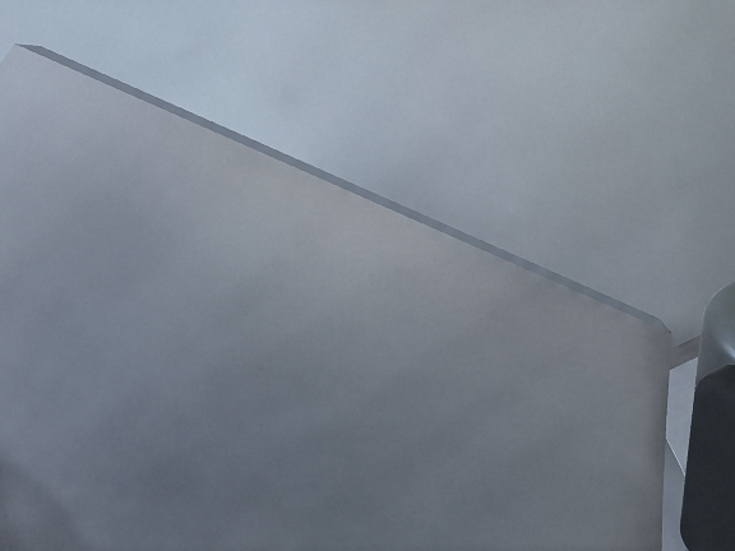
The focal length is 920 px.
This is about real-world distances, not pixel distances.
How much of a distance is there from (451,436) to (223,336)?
2.6cm

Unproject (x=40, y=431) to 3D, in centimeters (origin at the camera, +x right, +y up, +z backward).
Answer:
(-3.6, -1.7, -10.1)

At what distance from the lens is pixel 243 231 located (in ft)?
0.31

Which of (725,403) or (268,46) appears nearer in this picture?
(725,403)

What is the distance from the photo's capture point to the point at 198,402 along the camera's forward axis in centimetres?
9.9

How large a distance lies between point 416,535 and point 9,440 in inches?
1.83

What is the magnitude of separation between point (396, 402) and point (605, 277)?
14.0 cm

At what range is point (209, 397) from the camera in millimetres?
98

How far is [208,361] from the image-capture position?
0.10 meters

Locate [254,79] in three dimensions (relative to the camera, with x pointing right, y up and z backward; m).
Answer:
(-0.027, 0.048, -0.222)

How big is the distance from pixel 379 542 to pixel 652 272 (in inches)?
5.65

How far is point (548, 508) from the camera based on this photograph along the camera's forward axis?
97 mm

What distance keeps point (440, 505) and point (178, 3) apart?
0.16 m

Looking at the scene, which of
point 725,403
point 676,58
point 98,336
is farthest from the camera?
point 676,58

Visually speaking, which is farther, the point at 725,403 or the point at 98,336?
the point at 98,336

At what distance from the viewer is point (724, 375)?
0.253ft

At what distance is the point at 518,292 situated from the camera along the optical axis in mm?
93

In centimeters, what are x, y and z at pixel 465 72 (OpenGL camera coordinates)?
(2.3, 4.8, -21.7)

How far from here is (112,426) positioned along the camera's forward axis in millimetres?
100

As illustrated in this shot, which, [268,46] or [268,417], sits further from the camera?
[268,46]

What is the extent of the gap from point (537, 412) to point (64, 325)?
51mm

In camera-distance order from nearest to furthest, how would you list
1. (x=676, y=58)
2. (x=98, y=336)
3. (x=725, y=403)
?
(x=725, y=403)
(x=98, y=336)
(x=676, y=58)

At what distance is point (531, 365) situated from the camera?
0.09 meters
